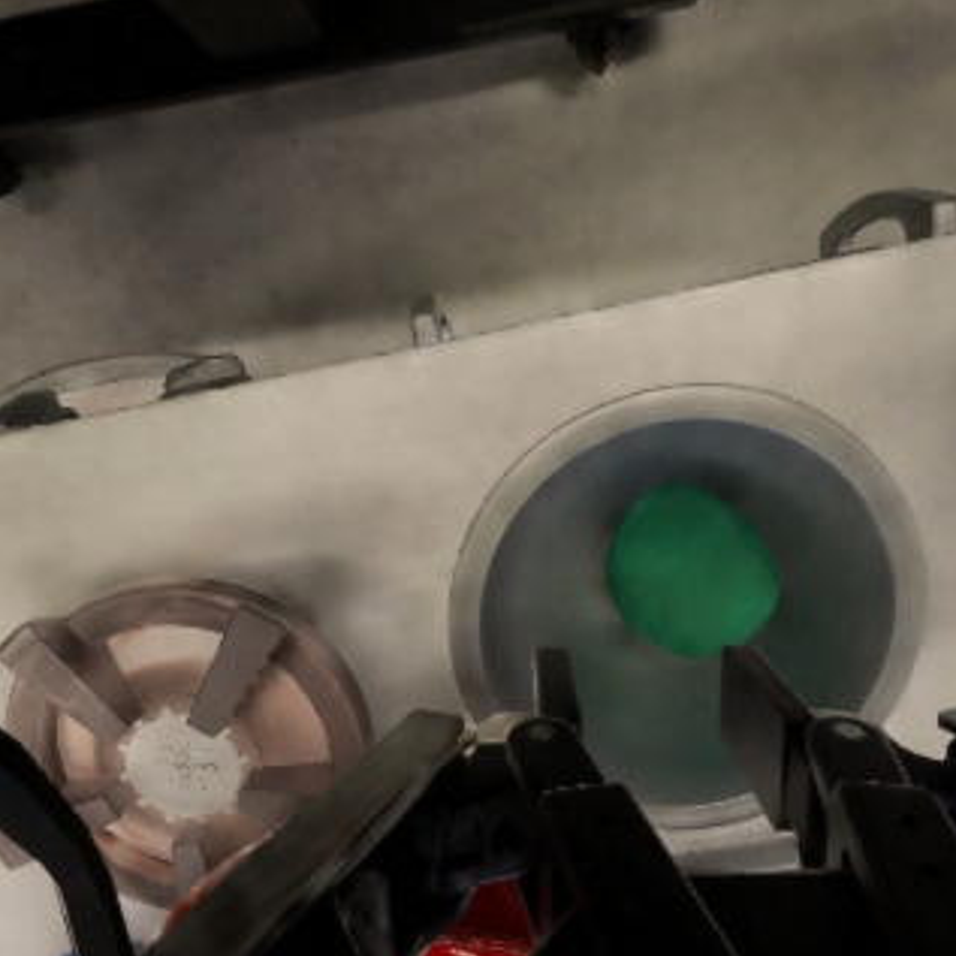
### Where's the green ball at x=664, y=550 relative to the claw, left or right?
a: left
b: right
b

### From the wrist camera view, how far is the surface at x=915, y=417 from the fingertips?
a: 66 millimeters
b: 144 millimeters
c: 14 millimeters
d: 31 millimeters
b

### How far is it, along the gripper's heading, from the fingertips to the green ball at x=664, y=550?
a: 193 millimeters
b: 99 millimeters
b

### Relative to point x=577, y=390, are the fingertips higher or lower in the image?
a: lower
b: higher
a

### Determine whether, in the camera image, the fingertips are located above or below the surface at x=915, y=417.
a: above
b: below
b

